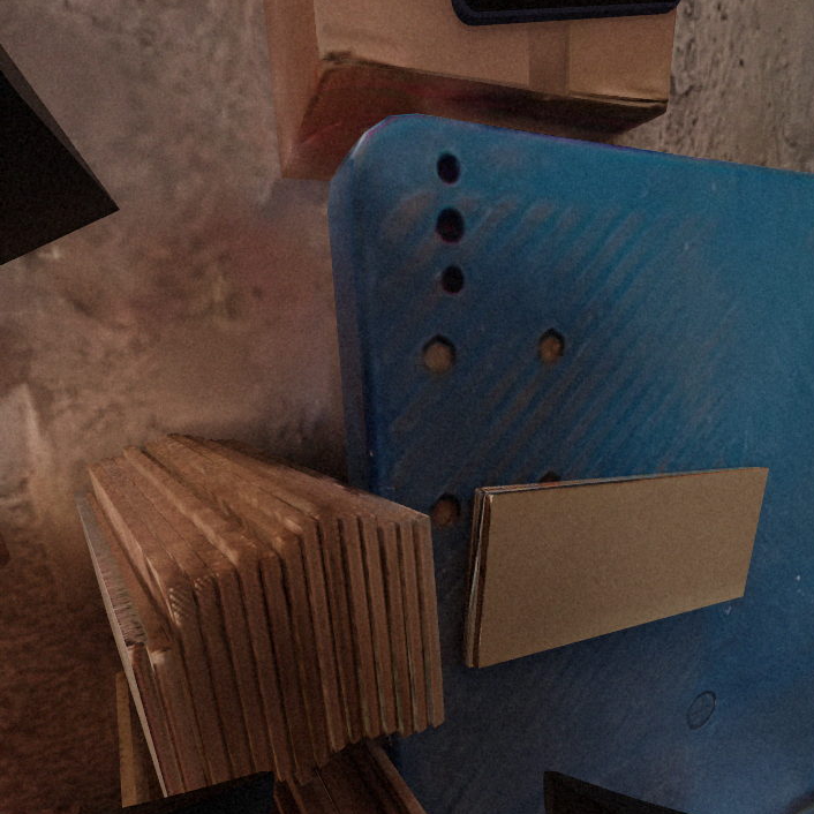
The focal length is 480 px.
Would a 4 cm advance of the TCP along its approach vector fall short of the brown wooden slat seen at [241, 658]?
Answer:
No.
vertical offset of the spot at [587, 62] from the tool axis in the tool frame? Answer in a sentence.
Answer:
It's 32 cm up in the gripper's frame.
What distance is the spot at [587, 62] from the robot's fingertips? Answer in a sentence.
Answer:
It measures 33 cm.
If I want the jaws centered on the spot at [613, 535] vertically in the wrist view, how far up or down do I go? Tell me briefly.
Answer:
Target offset 7 cm up.
